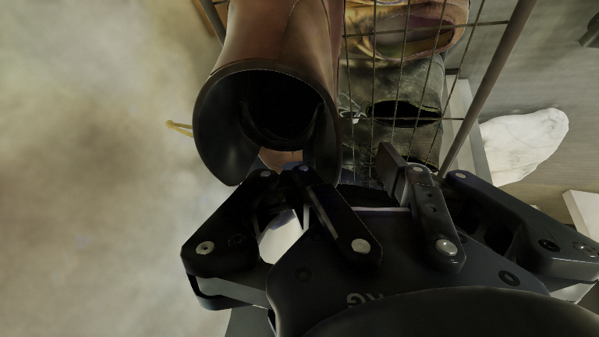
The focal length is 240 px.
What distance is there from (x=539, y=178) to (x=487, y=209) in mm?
1406

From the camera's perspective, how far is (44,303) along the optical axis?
0.326m

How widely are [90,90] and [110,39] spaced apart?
9.5 centimetres

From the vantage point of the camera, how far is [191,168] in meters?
0.569

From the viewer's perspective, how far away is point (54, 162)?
0.329 meters

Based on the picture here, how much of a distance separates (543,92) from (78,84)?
3.919 ft

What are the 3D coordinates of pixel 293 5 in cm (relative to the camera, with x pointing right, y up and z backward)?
(-0.3, 7.6, -11.0)

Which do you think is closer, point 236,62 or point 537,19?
point 236,62

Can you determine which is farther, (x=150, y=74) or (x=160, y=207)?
(x=160, y=207)

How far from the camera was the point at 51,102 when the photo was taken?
1.058 ft

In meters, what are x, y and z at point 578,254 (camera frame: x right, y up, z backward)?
(0.088, -0.027, -0.075)

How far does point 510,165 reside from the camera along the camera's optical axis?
91.8cm

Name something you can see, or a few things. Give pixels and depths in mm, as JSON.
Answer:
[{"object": "shoe rack", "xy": [504, 44], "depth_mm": 211}]

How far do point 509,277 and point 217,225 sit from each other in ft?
0.310

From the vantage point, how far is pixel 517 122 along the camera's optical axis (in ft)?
2.648

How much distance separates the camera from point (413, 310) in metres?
0.037

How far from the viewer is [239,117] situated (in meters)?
0.166

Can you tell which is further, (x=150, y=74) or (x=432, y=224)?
(x=150, y=74)
